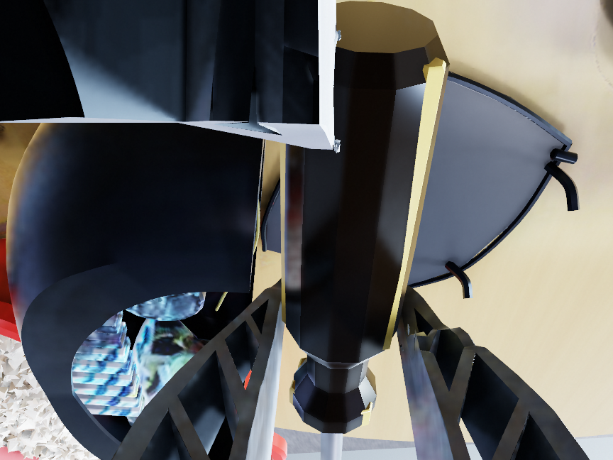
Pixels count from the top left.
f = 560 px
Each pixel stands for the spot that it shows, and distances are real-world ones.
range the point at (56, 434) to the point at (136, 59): 50.3 centimeters
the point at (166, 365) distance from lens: 33.9 centimeters
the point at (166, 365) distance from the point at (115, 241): 19.4 centimeters
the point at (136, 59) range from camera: 1.9 centimeters
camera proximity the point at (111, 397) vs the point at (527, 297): The point at (111, 397)
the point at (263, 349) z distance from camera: 9.0 centimeters
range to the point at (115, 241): 16.4 centimeters
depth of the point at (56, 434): 45.1 centimeters
